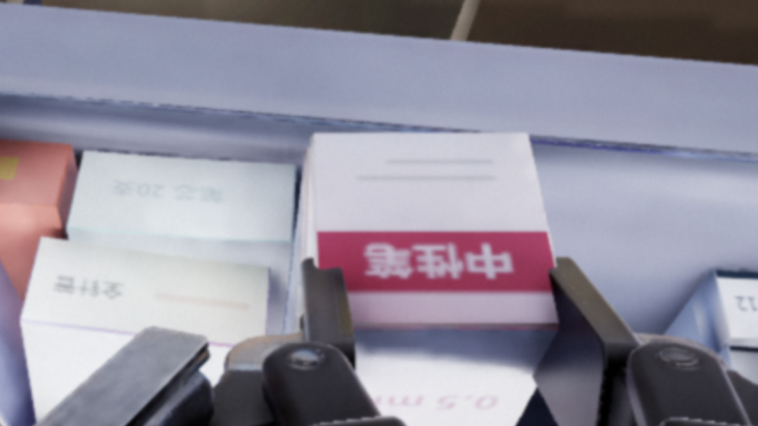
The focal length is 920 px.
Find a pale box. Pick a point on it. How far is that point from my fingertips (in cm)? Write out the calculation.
Where the fingertips would meet: pixel (431, 303), depth ≈ 16.9 cm
Pale box: pixel (203, 213), depth ≈ 27.0 cm
Forward = object depth - fingertip depth = 27.0 - 16.9 = 10.1 cm
Right of the fingertips ≈ -4.9 cm
Down from the fingertips ≈ -1.4 cm
Distance = √(forward² + right² + down²) = √(10.1² + (-4.9)² + (-1.4)²) = 11.3 cm
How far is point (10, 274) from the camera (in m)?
0.299
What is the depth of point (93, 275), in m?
0.264
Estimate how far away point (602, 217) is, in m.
0.300
